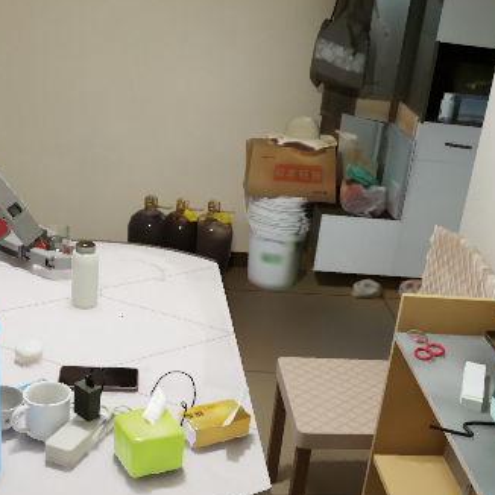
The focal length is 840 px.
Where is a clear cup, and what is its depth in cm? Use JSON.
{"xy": [52, 242], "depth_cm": 221.9}
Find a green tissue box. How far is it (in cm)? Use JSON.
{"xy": [160, 438], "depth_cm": 150.2}
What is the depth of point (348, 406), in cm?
239.6
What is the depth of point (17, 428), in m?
1.547
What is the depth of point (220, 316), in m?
2.158
